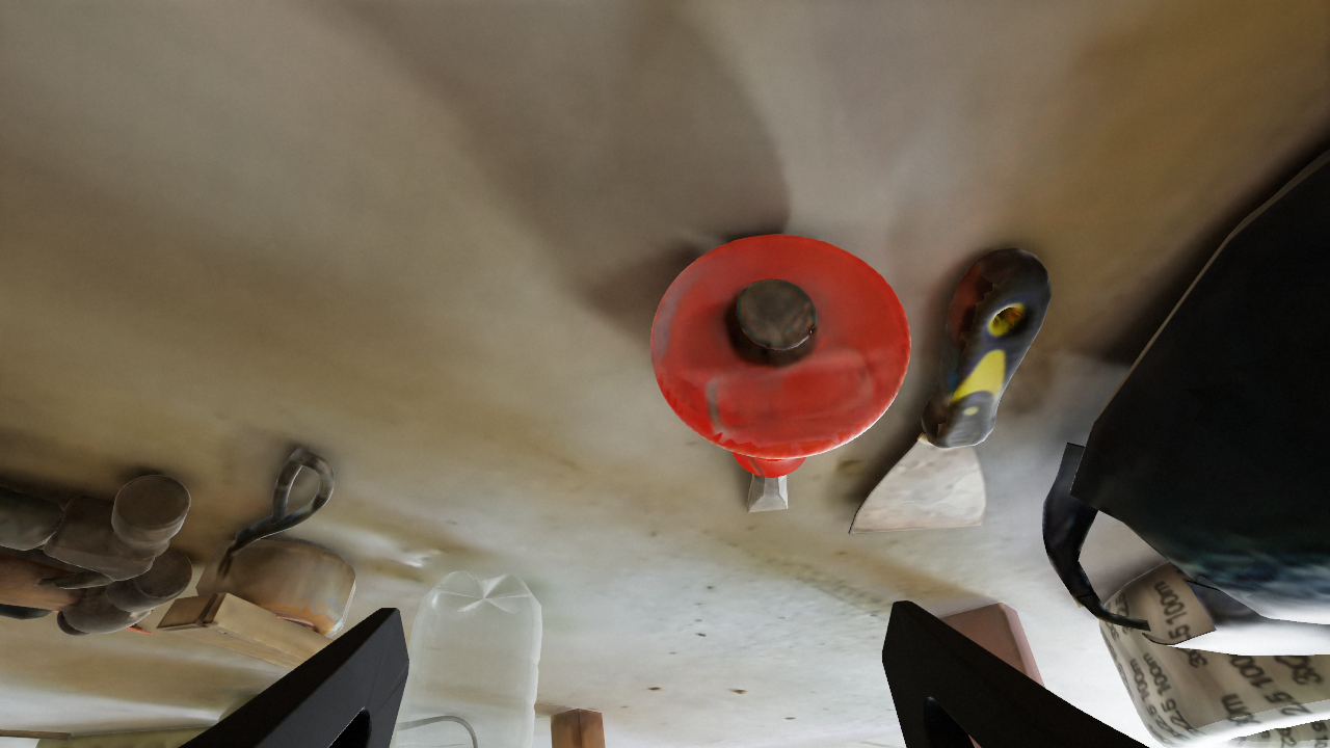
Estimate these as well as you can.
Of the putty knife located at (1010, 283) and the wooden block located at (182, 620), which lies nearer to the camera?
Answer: the putty knife
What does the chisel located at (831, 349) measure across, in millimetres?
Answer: 76 millimetres
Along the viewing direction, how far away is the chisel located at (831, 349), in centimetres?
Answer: 17.4 centimetres
